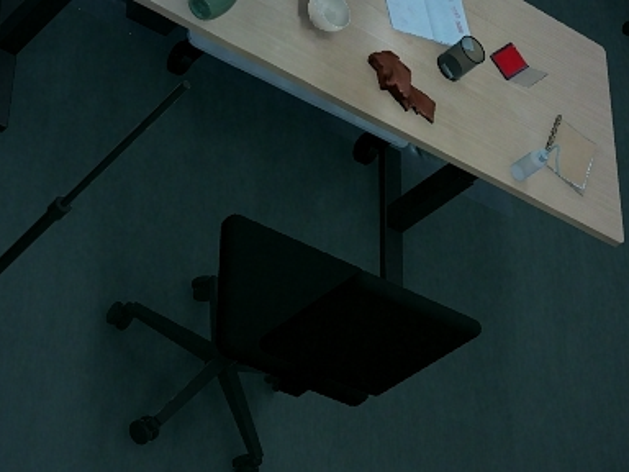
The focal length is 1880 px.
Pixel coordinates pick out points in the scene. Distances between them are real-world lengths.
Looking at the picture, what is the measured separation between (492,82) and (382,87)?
1.510 feet

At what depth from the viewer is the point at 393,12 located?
16.433ft

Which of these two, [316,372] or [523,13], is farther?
[523,13]

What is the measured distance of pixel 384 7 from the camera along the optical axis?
4997 mm

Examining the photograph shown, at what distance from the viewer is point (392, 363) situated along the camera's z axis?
4444 mm

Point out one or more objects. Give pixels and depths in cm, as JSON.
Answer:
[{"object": "translucent squeeze bottle", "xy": [529, 163], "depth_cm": 497.1}, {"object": "black chair", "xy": [289, 336], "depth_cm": 435.1}, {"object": "reddish-brown cloth", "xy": [400, 79], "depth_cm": 483.1}, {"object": "brown spiral notebook", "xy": [577, 145], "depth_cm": 526.1}, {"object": "black pen holder", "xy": [454, 63], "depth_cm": 499.1}]

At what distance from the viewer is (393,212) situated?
572.4cm

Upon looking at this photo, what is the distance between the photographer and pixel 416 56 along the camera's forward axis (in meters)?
4.99

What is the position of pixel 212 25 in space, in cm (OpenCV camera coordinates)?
(-24.6, -50.7, 452.7)

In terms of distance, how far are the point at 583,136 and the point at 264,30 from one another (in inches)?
44.19

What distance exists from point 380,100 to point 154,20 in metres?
0.96

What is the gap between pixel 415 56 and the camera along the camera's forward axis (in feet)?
16.36

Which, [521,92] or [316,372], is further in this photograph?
[521,92]

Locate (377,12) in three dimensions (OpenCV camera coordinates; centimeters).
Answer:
(16.7, -59.1, 496.9)

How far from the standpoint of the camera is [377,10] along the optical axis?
4.97 metres

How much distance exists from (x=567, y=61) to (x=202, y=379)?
147.4 cm

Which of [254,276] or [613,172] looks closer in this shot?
[254,276]

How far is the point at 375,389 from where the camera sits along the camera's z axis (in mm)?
4548
